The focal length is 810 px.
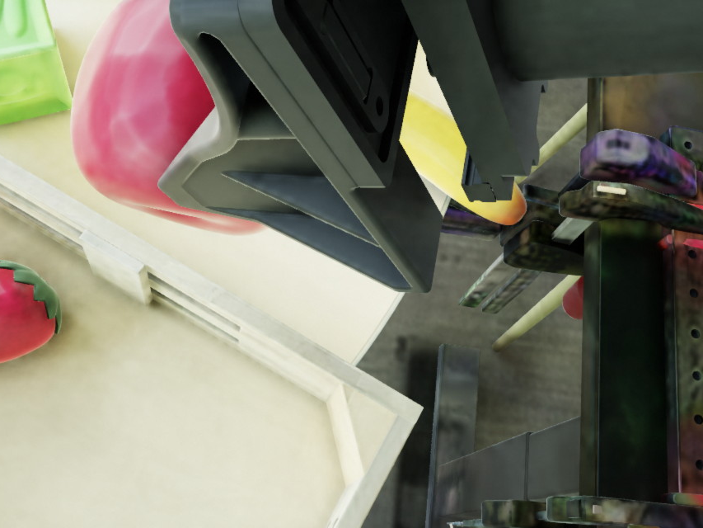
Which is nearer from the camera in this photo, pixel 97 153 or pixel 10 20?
pixel 97 153

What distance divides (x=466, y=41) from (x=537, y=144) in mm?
55

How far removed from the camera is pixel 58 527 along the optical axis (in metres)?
0.362

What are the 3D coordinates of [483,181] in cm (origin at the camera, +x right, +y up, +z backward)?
(2.9, 1.8, -17.9)

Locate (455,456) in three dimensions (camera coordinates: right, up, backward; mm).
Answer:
(177, -328, -1377)

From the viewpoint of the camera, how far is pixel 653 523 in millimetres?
415

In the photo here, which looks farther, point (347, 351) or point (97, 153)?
point (347, 351)

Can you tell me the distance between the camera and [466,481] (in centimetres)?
119.5

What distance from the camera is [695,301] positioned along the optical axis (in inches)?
18.98

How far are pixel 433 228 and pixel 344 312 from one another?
0.773 ft

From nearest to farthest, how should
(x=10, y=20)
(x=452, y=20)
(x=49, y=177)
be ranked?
(x=452, y=20)
(x=10, y=20)
(x=49, y=177)

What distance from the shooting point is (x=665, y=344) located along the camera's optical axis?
48.2cm

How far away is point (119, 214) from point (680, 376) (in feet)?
1.069

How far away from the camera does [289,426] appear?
0.393 meters

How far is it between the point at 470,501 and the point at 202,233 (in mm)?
852

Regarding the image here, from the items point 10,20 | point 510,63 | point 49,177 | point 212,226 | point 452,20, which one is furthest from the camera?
point 49,177

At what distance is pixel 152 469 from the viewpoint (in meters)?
0.376

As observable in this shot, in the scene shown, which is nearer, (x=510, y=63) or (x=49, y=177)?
(x=510, y=63)

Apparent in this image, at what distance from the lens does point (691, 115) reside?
54.3cm

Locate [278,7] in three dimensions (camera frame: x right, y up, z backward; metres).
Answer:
(-0.009, 0.034, -0.106)

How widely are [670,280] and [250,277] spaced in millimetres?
256

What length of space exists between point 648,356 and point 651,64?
366mm

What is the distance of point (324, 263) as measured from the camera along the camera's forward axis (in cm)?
43.1
